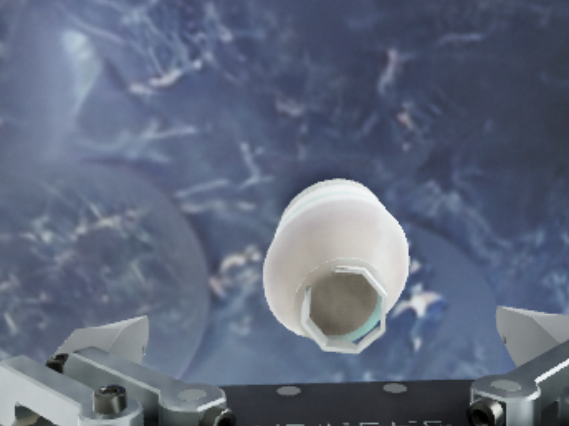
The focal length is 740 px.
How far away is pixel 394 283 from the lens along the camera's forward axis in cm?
28.7

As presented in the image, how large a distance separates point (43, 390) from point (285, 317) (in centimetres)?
17.1

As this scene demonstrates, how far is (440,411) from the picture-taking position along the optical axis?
0.424 feet

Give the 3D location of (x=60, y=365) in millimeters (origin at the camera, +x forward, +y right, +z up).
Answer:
(153, -46, -31)

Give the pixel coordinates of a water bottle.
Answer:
(329, 263)

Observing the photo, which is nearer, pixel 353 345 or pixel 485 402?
pixel 485 402

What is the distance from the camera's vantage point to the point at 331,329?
26.4cm

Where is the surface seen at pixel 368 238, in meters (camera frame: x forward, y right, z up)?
(0.284, 0.032, -0.010)

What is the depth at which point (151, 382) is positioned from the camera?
129 mm

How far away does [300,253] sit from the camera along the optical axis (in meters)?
0.29

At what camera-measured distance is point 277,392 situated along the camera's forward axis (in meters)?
0.14

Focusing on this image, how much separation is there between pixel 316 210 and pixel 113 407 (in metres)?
0.20

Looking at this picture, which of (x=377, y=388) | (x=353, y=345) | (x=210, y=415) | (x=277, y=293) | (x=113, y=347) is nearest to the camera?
(x=210, y=415)

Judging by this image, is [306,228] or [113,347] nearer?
[113,347]

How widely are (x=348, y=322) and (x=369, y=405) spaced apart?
5.15 inches

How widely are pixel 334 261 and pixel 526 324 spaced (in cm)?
8.2

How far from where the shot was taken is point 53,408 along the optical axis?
127 mm

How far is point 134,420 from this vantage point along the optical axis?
0.12m
